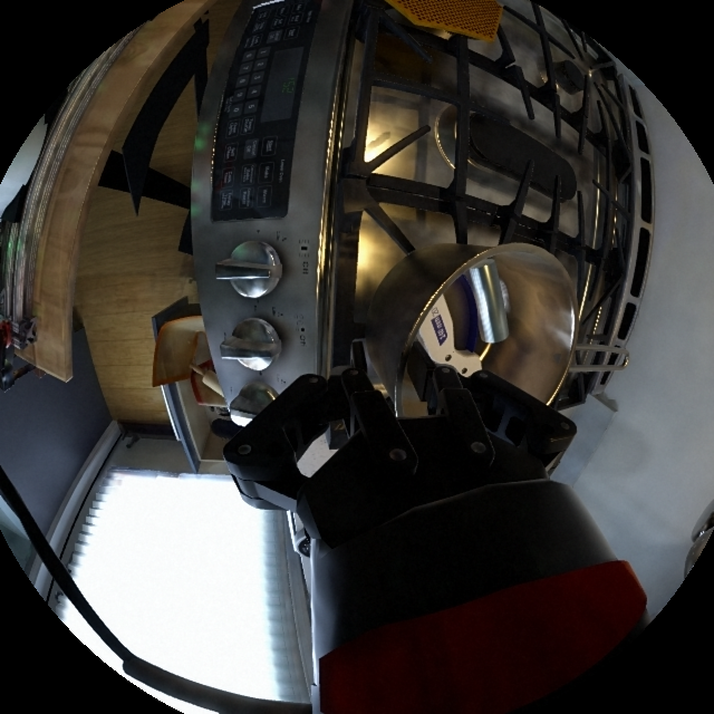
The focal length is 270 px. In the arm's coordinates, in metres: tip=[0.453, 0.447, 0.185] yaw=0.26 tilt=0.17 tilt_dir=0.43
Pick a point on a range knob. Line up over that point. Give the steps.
Range knob: at (256, 259)
Going straight down, the gripper lands at: (341, 300)
Error right in the picture ≈ -0.086 m
Error up in the picture ≈ 0.055 m
Picture right, in the arm's axes = (cos(yaw), sin(yaw)) = (cos(0.26), sin(0.26)) = (0.966, 0.257)
Picture up, in the arm's axes = (-sin(yaw), cos(yaw)) = (-0.257, 0.966)
Move = error right × picture right + error up × picture up = -0.086 × (0.966, 0.257) + 0.055 × (-0.257, 0.966) = (-0.097, 0.031) m
New position = tip + move = (0.453, 0.447) + (-0.097, 0.031) = (0.356, 0.478) m
Length of the move = √((-0.097)² + 0.031²) = 0.102 m
Lined up already (within 0.02 m)? 0.102 ≥ 0.02, so no
